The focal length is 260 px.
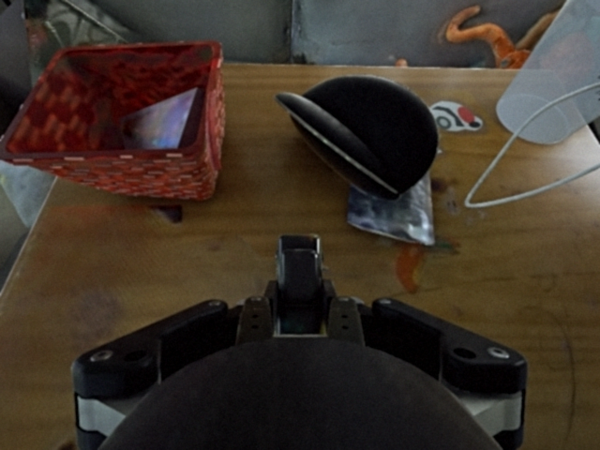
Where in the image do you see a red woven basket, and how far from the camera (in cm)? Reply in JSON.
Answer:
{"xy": [69, 138], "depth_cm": 22.3}

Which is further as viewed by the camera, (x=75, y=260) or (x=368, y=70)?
(x=368, y=70)

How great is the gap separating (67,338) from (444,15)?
3.963 feet

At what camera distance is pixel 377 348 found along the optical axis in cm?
11.8

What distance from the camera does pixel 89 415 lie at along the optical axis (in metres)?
0.074

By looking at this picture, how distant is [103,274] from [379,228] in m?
0.251

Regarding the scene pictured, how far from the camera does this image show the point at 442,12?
0.859 m

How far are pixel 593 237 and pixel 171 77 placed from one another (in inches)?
17.17

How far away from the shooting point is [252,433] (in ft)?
0.081

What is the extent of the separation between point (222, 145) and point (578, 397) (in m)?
0.387

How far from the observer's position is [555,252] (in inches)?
9.86

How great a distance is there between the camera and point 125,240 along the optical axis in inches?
9.97

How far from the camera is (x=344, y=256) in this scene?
0.813 ft

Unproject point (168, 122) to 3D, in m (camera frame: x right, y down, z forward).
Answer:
(-0.105, -0.082, 0.211)

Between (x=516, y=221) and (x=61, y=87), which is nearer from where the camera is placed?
(x=61, y=87)

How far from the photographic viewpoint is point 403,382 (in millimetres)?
36

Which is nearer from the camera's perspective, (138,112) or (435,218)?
(138,112)

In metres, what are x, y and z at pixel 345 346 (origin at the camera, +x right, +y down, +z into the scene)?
(0.007, 0.019, 0.041)
